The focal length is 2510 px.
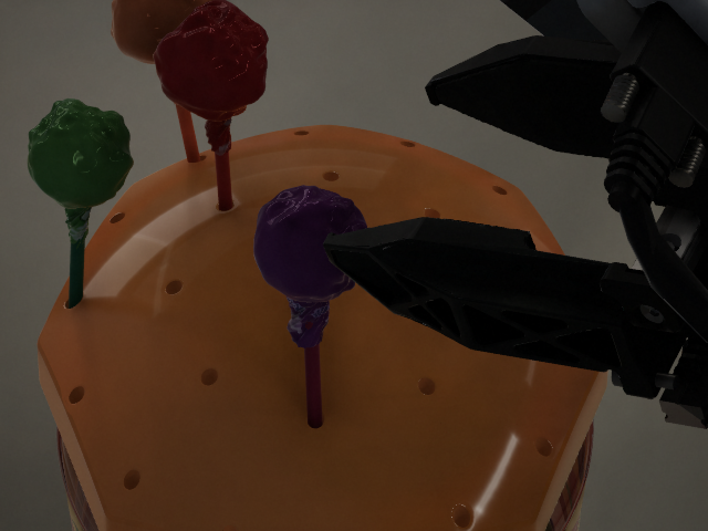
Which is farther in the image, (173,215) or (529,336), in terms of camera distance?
(173,215)

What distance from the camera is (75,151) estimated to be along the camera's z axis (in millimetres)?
612

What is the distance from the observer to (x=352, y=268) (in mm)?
531

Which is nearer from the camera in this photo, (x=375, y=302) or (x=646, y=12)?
(x=646, y=12)

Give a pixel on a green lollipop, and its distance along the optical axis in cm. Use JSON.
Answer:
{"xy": [75, 163], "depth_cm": 61.2}

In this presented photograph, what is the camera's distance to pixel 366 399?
63.2cm

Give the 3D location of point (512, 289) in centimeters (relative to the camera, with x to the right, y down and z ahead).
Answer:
(3.2, 0.5, 49.7)

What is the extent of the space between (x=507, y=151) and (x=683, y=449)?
0.145m

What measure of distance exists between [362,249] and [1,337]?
411mm

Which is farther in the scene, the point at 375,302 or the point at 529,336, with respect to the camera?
the point at 375,302

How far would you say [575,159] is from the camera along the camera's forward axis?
95.6 cm

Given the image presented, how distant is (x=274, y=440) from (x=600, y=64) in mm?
150

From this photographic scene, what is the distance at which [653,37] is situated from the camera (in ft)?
1.418

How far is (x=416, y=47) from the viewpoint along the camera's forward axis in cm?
98.9

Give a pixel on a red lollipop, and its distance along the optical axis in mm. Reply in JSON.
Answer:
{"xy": [214, 56], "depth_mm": 606}

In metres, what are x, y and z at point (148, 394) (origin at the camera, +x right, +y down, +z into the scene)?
(-0.052, 0.033, 0.641)

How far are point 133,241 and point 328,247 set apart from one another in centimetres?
15.2

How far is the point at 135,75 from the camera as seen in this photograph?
0.980 m

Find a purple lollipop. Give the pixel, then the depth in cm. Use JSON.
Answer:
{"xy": [285, 249], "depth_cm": 57.1}

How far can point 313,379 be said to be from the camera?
0.617 metres
